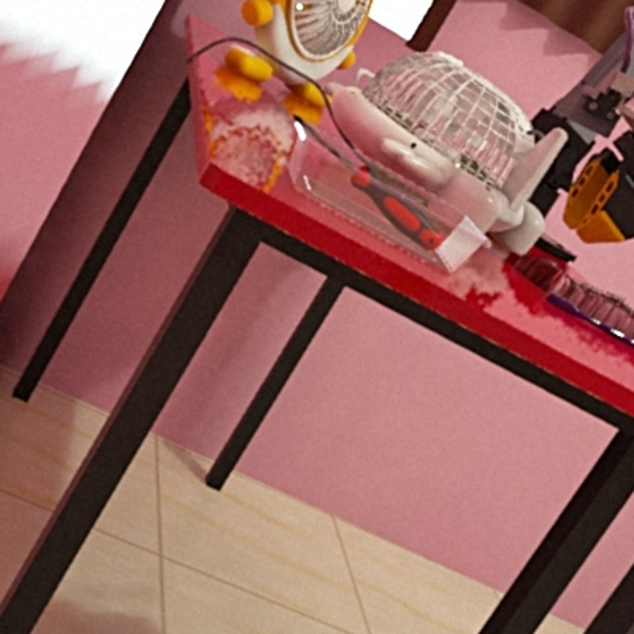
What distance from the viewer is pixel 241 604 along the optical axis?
1798 millimetres

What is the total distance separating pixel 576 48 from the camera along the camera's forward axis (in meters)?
2.028

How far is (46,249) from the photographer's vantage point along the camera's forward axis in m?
2.020

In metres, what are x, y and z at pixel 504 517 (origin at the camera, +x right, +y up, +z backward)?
(0.384, -0.409, -2.356)

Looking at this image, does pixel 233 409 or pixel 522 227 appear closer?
pixel 522 227

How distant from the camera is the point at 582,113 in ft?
3.187

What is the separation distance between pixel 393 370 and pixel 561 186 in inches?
29.50

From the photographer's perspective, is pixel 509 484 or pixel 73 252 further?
pixel 509 484

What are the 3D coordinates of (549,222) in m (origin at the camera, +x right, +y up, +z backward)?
(0.436, 0.177, -2.140)

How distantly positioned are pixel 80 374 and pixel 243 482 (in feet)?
1.226

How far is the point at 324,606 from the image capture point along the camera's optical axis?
194.0 cm

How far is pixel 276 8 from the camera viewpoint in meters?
1.400

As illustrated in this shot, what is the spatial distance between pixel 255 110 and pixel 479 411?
121.4 centimetres

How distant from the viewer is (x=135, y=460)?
2.036 m

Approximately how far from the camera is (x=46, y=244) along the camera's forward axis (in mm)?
2017

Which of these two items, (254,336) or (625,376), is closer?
(625,376)

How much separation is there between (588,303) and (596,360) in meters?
0.232
